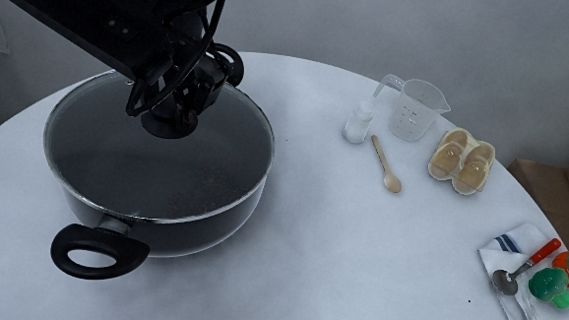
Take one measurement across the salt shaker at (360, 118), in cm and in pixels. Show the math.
Physical span ≈ 7.9 cm
Edge pixels: (349, 142), (369, 102)
Span in the image = √((369 - 349)² + (142 - 102)²) = 45 px
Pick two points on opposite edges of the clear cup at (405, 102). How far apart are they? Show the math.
Physical span ≈ 9.4 cm
Edge pixels: (389, 118), (429, 82)
Span in the image = √((429 - 389)² + (118 - 82)²) = 54 px
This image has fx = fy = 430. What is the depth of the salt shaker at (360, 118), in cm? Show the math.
Distance = focal length × physical span / span in the image = 430 × 7.9 / 45 = 75.5 cm
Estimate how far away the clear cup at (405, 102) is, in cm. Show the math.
Distance = focal length × physical span / span in the image = 430 × 9.4 / 54 = 74.9 cm
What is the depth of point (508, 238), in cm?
68.7
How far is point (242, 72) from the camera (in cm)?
62.5
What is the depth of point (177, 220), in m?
0.431
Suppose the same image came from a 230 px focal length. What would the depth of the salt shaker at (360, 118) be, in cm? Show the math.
Distance = focal length × physical span / span in the image = 230 × 7.9 / 45 = 40.4 cm
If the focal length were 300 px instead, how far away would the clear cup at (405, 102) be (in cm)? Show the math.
Distance = focal length × physical span / span in the image = 300 × 9.4 / 54 = 52.2 cm
